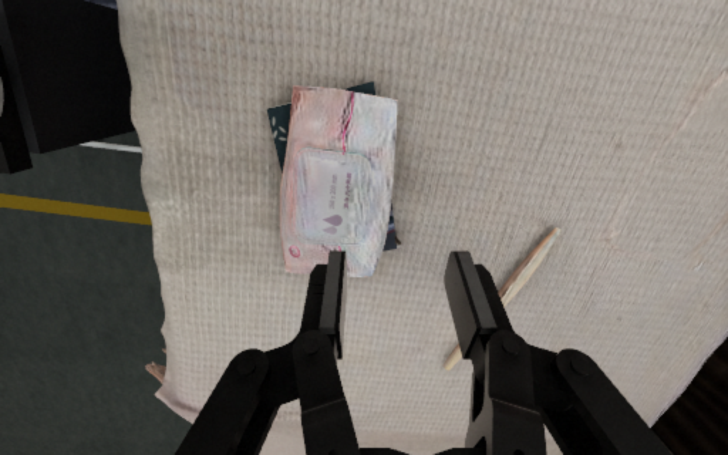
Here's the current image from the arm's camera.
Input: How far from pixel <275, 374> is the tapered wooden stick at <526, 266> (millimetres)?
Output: 332 millimetres
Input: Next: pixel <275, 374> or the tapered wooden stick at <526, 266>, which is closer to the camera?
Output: Pixel <275, 374>
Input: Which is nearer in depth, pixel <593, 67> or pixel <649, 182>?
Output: Pixel <593, 67>
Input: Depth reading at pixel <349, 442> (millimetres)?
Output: 75 millimetres
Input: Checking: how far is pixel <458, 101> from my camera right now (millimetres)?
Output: 293 millimetres
